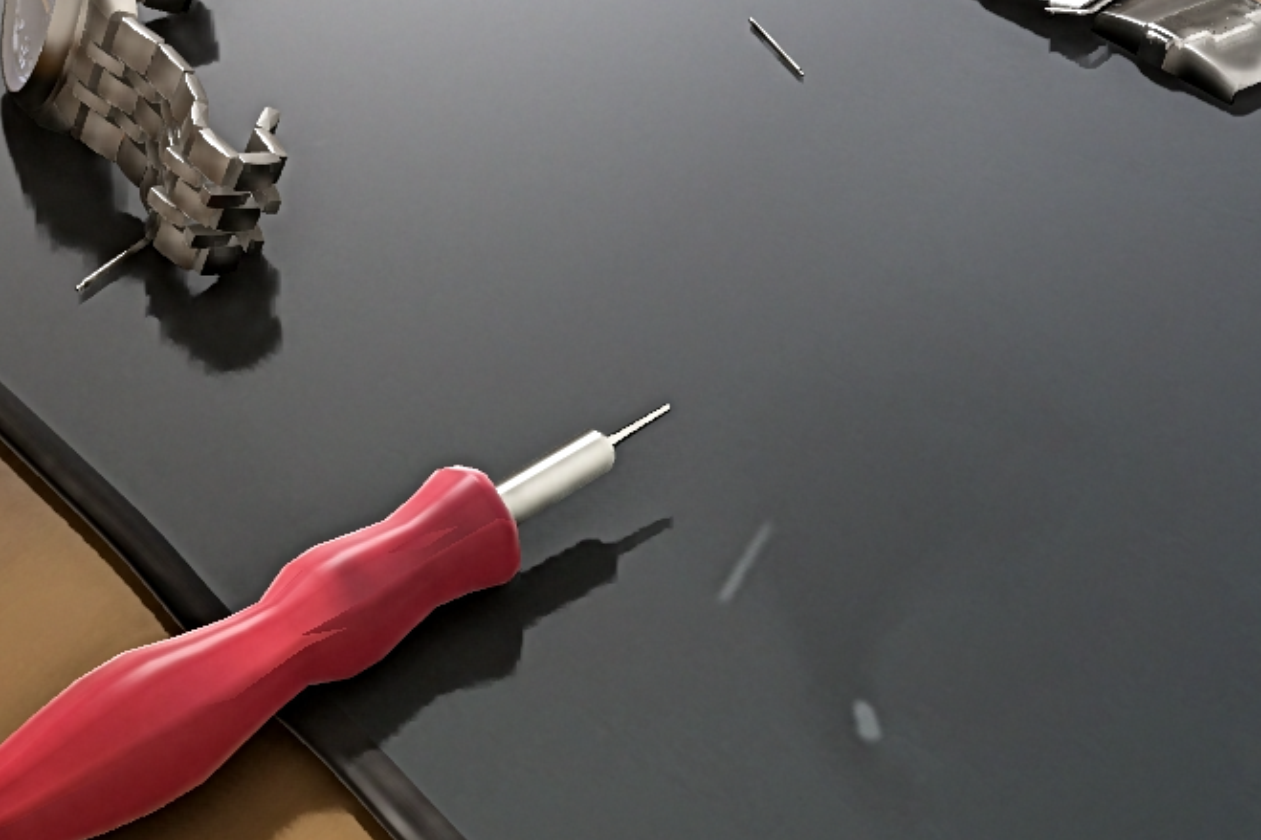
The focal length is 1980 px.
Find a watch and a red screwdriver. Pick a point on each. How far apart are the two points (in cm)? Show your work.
Watch: pixel (81, 44), depth ≈ 29.5 cm
Red screwdriver: pixel (123, 756), depth ≈ 20.6 cm
Offset across the image ≈ 9.4 cm
Depth offset = 29.5 − 20.6 = 8.9 cm
Straight-line distance = √(offset across the image² + depth offset²) = √(9.4² + 8.9²) = 12.9 cm
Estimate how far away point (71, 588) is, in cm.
24.4
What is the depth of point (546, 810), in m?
0.21
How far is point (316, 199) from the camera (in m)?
0.30
